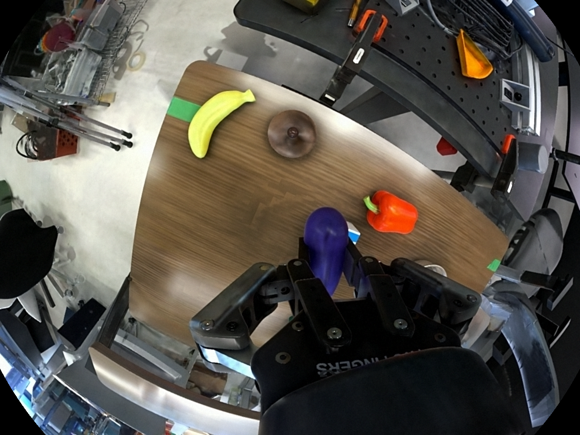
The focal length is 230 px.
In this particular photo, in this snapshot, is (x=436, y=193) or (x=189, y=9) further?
(x=189, y=9)

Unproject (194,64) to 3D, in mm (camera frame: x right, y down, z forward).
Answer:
(-120, -193, 220)

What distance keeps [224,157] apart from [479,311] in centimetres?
204.4

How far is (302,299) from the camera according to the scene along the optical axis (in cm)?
8.9

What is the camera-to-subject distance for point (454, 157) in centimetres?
91.6

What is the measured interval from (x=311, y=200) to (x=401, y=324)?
8.34 inches

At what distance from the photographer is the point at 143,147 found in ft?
2.916

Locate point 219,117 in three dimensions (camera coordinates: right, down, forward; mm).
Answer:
(-77, -110, 222)

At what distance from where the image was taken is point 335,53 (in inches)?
8.04

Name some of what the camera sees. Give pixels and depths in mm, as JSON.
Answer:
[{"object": "bell pepper", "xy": [394, 211], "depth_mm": 232}, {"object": "yellow banana", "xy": [232, 100], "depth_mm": 215}, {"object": "brown disc", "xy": [299, 139], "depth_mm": 234}, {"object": "wedge tray", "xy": [475, 69], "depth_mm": 186}]

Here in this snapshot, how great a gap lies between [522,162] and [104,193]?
1569mm

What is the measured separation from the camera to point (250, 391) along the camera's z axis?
1.325 meters

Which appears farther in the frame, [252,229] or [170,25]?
[170,25]

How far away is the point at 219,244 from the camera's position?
0.288m

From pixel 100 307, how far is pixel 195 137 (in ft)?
5.546

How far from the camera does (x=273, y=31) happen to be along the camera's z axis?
20.1 cm

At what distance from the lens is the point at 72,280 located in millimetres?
1020
